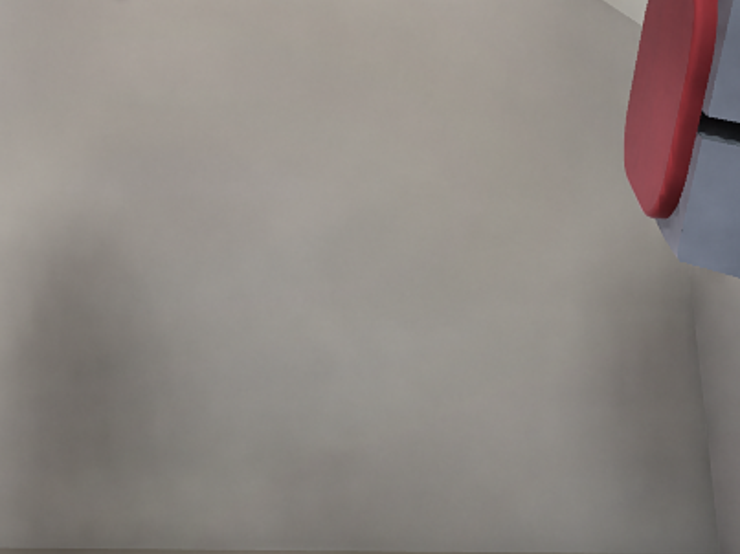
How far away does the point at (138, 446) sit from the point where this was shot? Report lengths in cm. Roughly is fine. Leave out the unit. 19
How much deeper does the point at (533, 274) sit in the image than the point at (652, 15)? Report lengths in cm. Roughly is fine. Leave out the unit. 8
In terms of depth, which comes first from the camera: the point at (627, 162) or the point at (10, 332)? point at (627, 162)
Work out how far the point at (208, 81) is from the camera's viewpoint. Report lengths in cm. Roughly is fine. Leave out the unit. 21
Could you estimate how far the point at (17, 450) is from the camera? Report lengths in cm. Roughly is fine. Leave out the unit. 19
